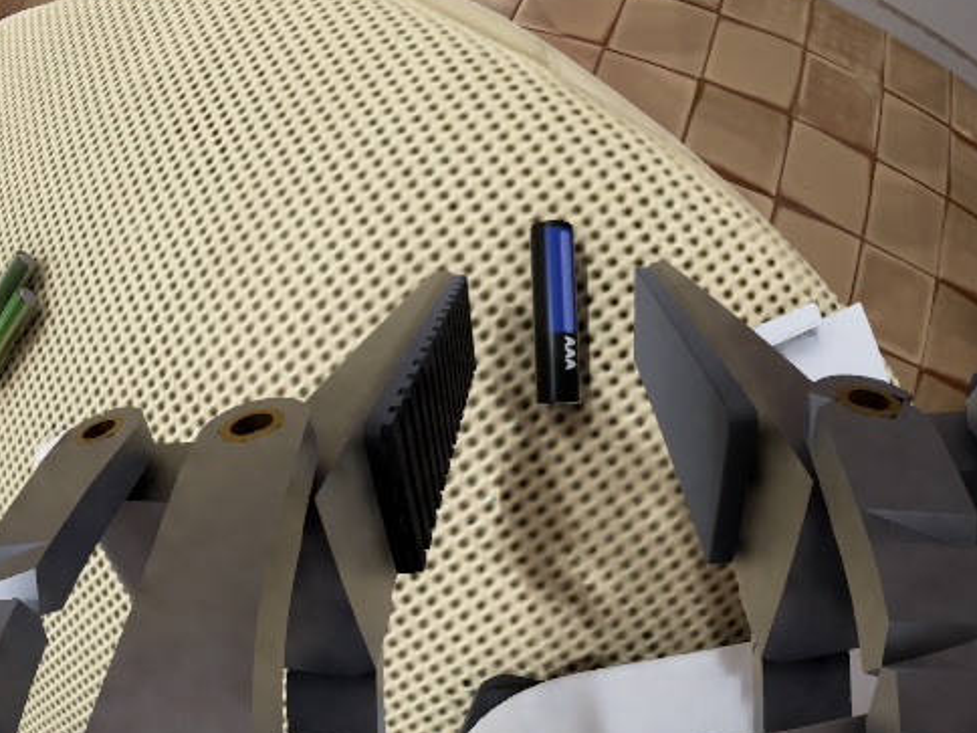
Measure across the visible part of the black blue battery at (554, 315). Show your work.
True size: about 4.4 cm
Edges: (551, 220), (558, 407)
Size in the image = sqrt((558 - 551)^2 + (407 - 220)^2) = 187 px
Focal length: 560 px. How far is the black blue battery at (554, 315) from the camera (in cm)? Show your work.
Depth = focal length * true size / size in the image = 560 * 4.4 / 187 = 13.2 cm
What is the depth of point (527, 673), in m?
0.137
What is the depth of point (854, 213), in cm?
94.2
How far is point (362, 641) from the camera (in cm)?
5.0
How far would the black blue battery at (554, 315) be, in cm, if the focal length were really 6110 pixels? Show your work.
Depth = focal length * true size / size in the image = 6110 * 4.4 / 187 = 143.8 cm
